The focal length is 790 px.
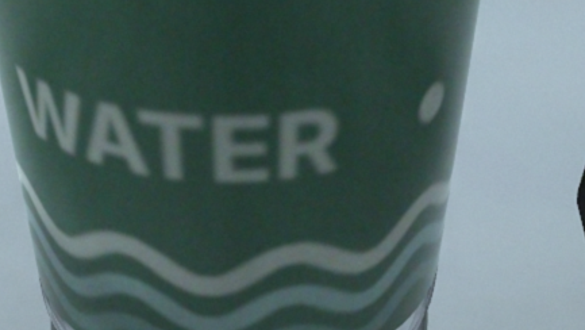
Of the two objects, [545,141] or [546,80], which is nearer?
[545,141]

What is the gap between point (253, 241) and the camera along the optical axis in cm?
8.7

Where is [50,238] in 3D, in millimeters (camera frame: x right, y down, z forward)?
(-30, 9, 98)

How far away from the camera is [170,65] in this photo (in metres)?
0.074

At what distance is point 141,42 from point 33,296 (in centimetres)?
14.5

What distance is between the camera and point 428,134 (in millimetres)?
91

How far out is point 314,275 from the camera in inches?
3.61

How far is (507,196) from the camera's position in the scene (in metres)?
0.241

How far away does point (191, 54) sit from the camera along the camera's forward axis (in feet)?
0.240

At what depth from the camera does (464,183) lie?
0.246 m

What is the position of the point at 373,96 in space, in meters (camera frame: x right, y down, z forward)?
(0.008, -0.007, 0.081)

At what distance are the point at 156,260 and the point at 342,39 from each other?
0.033 meters

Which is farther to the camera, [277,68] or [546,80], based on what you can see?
[546,80]

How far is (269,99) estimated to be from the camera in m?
0.077

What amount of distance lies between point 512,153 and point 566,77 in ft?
0.202

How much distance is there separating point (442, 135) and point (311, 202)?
0.020m

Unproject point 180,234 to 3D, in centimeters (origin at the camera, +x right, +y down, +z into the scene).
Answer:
(-1.2, 0.8, 8.6)

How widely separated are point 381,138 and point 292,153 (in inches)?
0.41

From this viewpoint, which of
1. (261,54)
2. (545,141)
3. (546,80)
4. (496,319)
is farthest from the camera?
(546,80)

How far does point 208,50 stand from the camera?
7.3 centimetres

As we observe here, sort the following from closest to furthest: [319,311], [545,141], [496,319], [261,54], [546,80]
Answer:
[261,54] < [319,311] < [496,319] < [545,141] < [546,80]

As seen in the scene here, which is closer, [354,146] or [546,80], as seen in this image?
[354,146]

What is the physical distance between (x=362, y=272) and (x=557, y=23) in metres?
0.280
